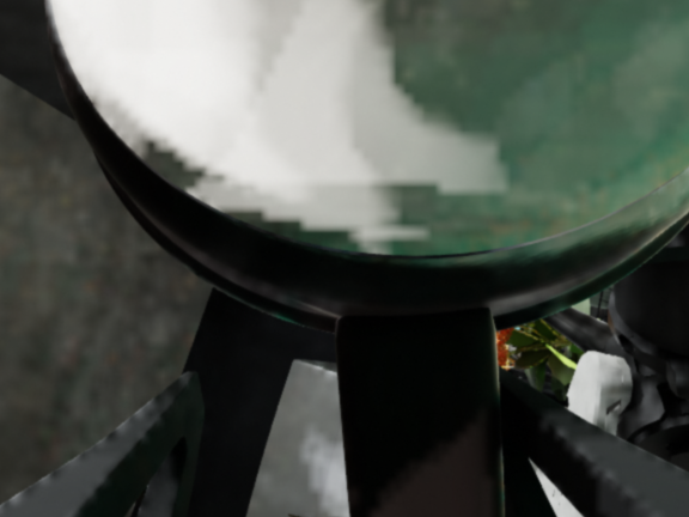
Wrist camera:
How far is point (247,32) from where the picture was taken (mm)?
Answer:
86
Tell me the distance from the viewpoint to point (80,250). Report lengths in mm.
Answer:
1731
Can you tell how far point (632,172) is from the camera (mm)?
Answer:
79
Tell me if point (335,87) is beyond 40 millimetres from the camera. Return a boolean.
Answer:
true
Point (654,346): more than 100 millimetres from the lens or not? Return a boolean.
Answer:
true
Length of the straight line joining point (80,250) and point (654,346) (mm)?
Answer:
1956
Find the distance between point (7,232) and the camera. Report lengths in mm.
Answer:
1452
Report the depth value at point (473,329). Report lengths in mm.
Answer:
88
